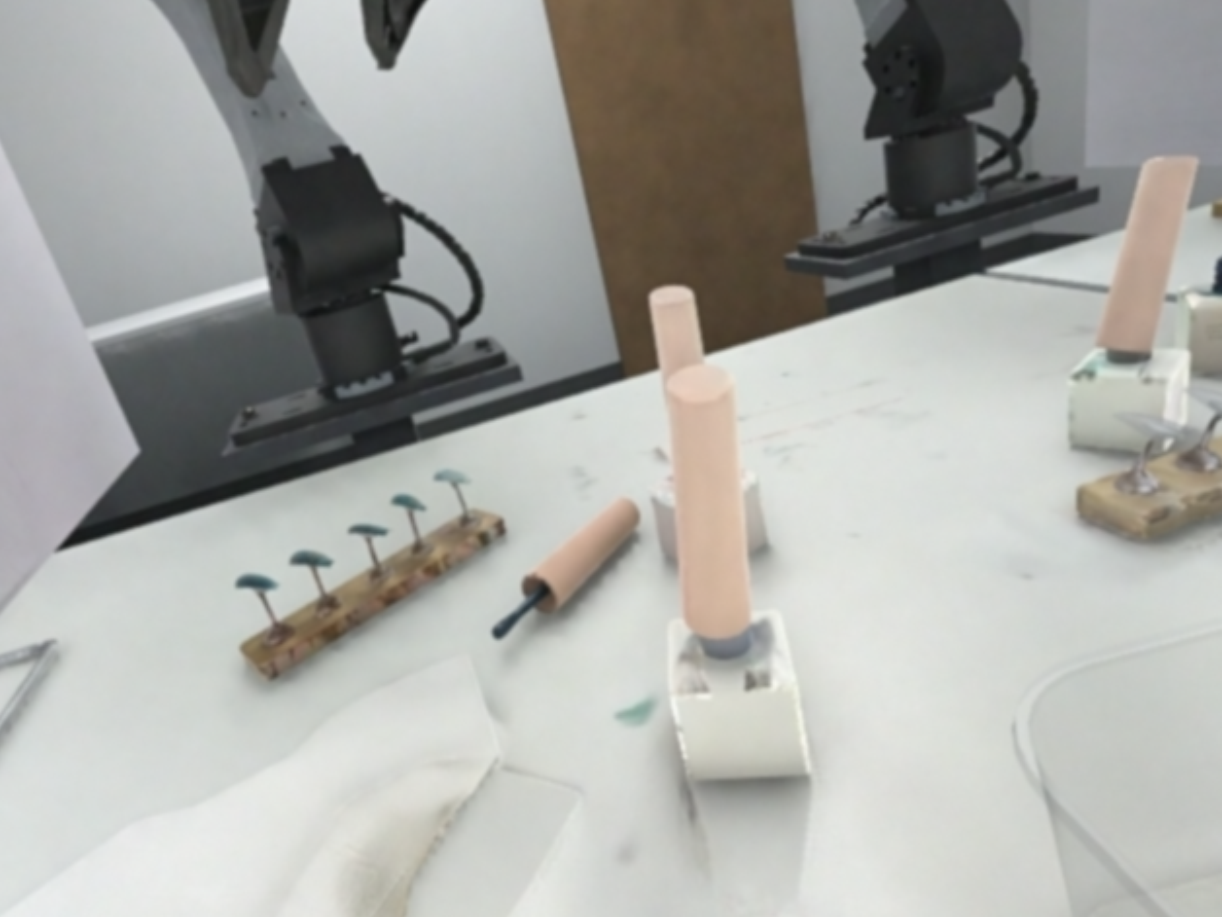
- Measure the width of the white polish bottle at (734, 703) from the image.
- It measures about 2.7 cm.
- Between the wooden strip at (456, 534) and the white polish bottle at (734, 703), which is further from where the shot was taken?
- The more distant is the wooden strip.
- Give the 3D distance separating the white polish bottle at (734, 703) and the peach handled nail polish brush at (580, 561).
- Somewhere around 10.1 cm.
